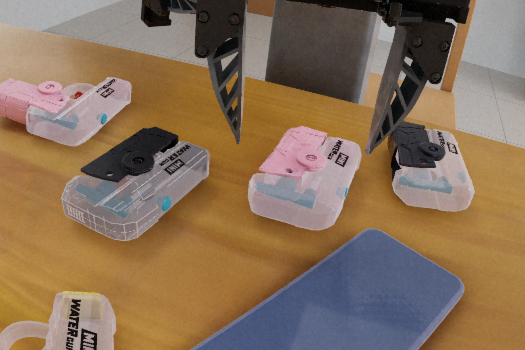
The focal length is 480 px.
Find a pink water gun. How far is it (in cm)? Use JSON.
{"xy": [297, 171], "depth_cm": 30.6}
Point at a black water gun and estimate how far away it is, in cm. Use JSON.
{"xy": [440, 179], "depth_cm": 32.7}
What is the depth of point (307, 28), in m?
0.53
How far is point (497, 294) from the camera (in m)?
0.27
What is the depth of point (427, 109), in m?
1.25
